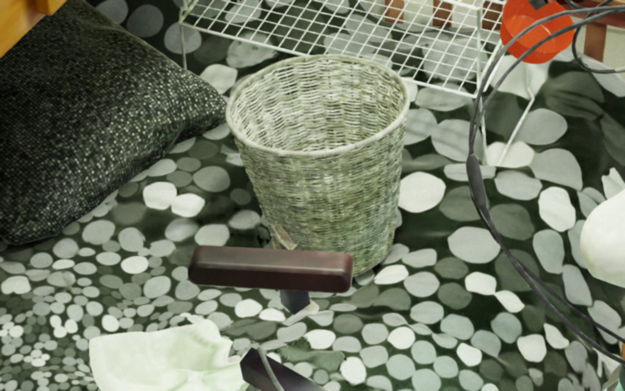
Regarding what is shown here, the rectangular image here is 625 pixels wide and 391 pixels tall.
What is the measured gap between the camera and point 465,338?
2346mm

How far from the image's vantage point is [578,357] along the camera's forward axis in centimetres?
245.7

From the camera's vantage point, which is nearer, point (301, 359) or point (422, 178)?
point (301, 359)

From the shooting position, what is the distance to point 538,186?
101.22 inches

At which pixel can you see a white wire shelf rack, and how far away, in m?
[293,52], 2.598 m

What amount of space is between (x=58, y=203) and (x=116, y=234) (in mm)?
107

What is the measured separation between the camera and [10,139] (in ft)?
8.178

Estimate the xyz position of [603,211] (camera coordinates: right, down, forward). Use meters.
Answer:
(0.350, 0.019, 1.850)

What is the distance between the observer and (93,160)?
2.521m

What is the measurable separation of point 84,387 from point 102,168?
429 mm

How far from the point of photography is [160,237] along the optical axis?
252.7 cm

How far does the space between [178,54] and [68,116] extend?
14.78 inches

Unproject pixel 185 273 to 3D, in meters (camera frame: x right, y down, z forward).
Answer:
(-0.202, 0.124, 2.444)

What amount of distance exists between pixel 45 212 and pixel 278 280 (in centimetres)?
94.8

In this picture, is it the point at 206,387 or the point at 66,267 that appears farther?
the point at 66,267

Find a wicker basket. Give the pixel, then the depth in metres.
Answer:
(364, 187), 2.288 metres

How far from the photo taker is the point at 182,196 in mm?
2546

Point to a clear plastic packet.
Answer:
(282, 239)

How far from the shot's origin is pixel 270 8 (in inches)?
113.42

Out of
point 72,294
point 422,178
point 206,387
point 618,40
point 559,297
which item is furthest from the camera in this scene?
point 618,40
